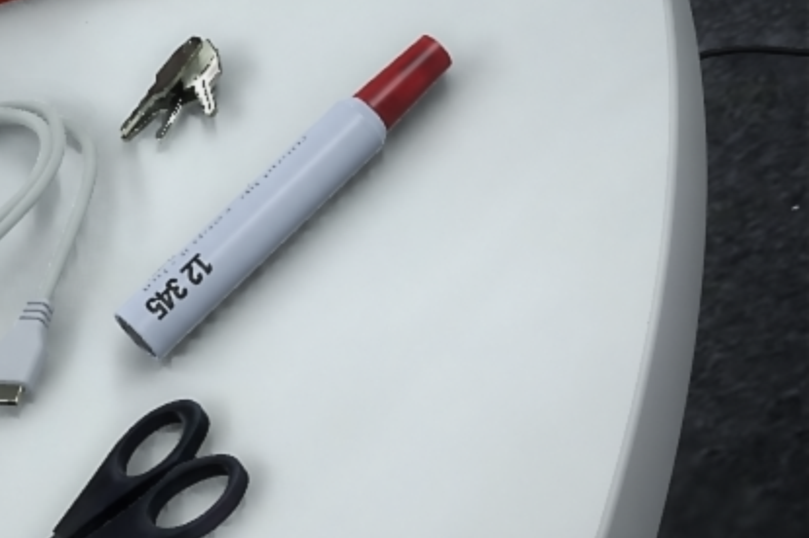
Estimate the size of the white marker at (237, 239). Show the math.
Actual size ≈ 9.7 cm
Endpoints: (132, 340), (372, 111)
Size in pixels = sqrt((372 - 132)^2 + (340 - 111)^2) = 332 px
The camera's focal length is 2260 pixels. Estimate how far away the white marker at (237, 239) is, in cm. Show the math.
Depth = focal length * actual size / size in pixels = 2260 * 9.7 / 332 = 66.0 cm
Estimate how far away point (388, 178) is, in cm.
65.5
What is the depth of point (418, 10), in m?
0.71
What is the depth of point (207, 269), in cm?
64.4
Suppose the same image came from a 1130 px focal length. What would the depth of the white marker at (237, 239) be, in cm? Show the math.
Depth = focal length * actual size / size in pixels = 1130 * 9.7 / 332 = 33.0 cm
